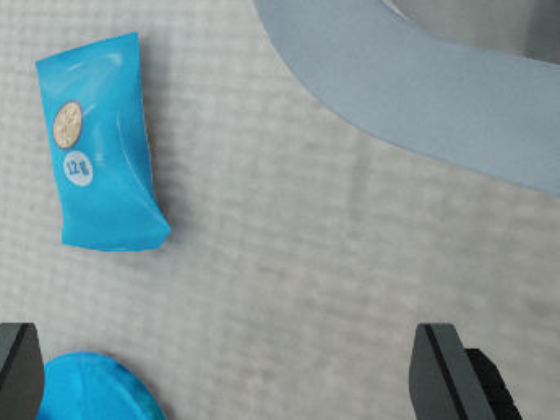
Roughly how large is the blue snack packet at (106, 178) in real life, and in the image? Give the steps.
Physical size ≈ 9.9 cm
Edges: (84, 45), (118, 251)
Apparent size = √((118 − 84)² + (251 − 45)²) = 209 px
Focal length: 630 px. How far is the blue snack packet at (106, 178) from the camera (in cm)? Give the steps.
Distance = focal length × physical size ÷ apparent size = 630 × 9.9 ÷ 209 = 29.8 cm
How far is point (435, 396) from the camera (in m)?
0.13
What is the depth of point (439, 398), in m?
0.12
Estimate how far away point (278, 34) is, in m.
0.07
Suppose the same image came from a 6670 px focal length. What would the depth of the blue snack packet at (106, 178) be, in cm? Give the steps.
Distance = focal length × physical size ÷ apparent size = 6670 × 9.9 ÷ 209 = 315.9 cm
